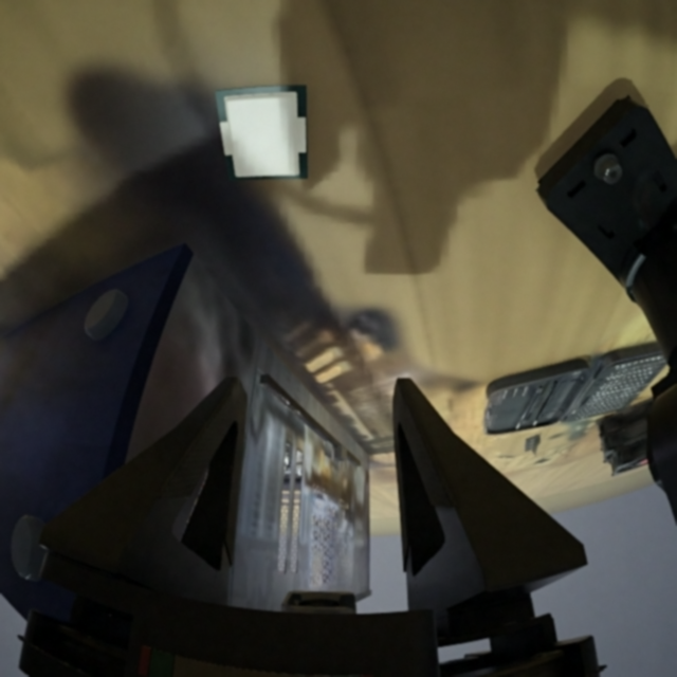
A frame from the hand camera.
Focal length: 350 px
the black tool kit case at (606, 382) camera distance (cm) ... 28
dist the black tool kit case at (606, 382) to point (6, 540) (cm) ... 49
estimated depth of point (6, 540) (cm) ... 10
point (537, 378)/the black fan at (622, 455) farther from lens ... black fan at (622, 455)
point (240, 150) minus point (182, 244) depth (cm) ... -5
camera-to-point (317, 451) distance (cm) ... 32
